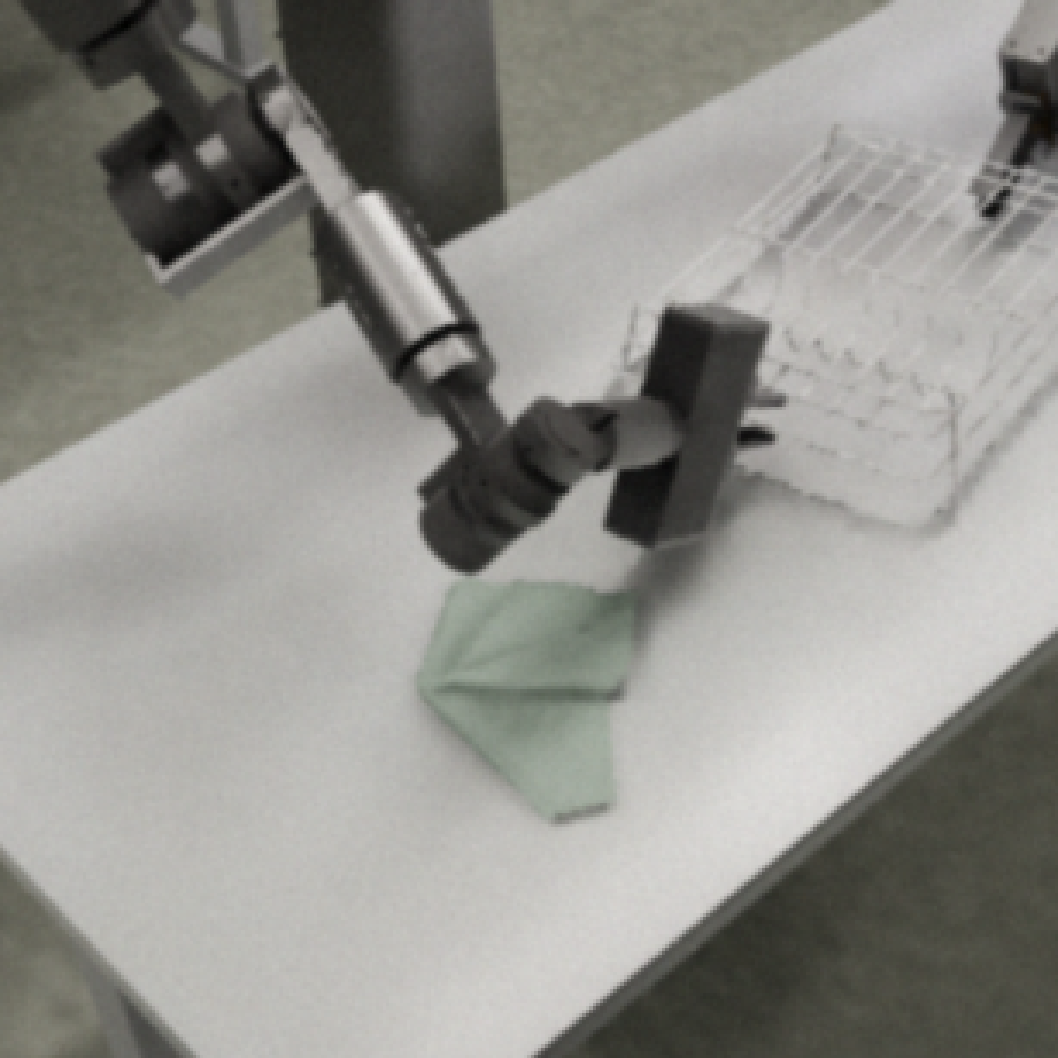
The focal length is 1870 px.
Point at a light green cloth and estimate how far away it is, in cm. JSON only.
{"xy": [518, 684], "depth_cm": 128.7}
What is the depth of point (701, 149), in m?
1.814
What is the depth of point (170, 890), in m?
1.196
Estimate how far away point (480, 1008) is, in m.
1.113
